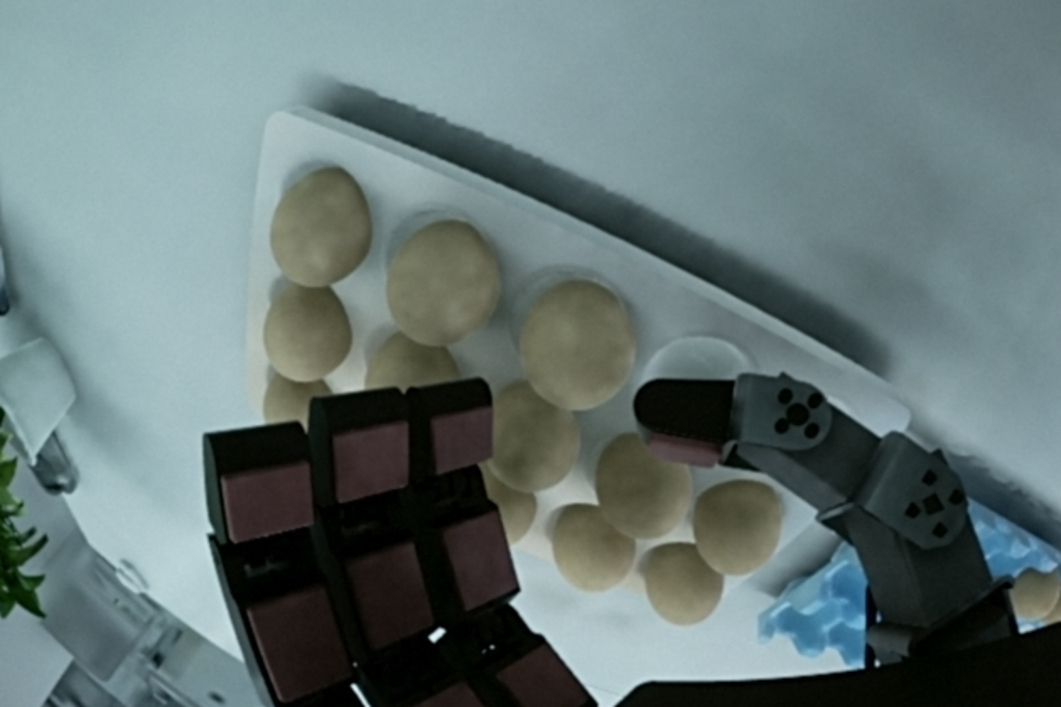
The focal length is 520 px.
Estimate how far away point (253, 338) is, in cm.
22.6
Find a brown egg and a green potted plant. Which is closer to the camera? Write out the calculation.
Brown egg: at (594, 334), depth ≈ 16.4 cm
Green potted plant: at (41, 377), depth ≈ 32.9 cm
Comparison: 16.4 < 32.9
Answer: brown egg
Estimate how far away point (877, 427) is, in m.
0.18
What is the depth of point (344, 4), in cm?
16.7
